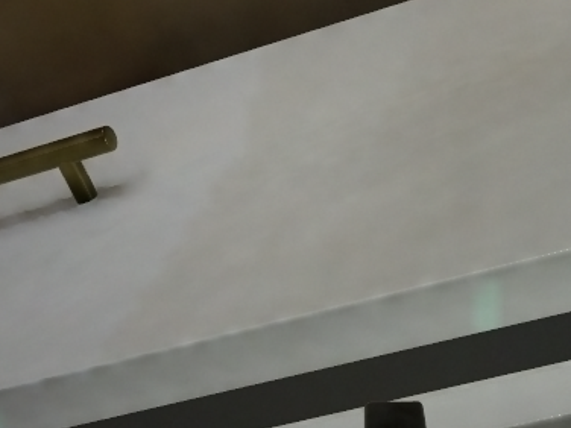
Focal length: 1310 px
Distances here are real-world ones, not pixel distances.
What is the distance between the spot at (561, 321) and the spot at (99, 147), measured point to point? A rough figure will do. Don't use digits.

ten inches

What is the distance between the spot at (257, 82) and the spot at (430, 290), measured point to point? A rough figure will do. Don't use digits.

nine inches

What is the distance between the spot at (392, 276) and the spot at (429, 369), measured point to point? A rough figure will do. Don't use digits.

twelve inches

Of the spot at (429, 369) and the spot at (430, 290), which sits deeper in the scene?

the spot at (429, 369)

